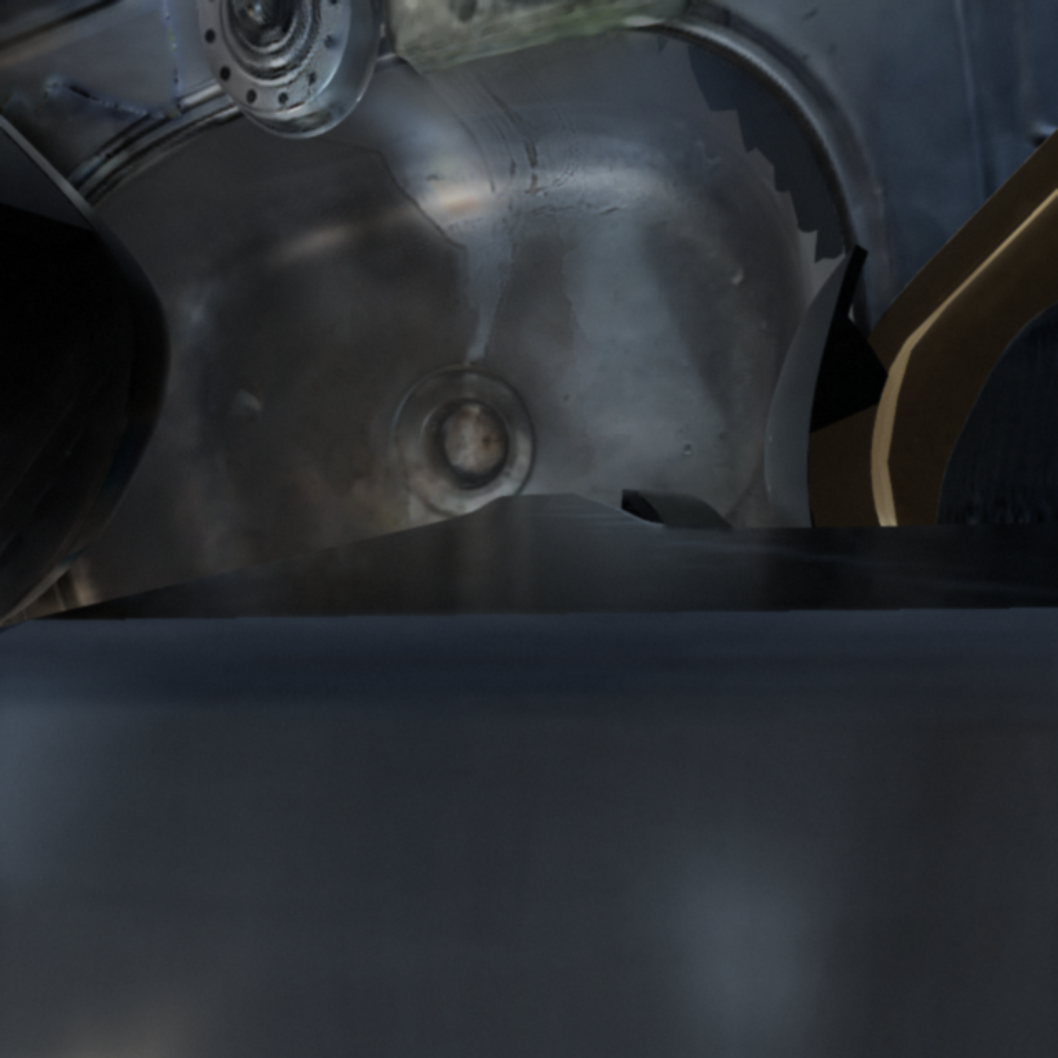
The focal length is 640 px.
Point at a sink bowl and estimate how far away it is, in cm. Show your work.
Pixel: (762, 102)
Edge pixels: (668, 20), (856, 239)
Apparent span = √((856 − 668)² + (239 − 20)²) = 289 px
True span ≈ 11.0 cm
Depth = focal length × true span / apparent span = 640 × 11.0 / 289 = 24.4 cm
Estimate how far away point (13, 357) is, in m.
0.308
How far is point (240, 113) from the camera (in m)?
0.302
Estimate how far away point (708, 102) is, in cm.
27.2
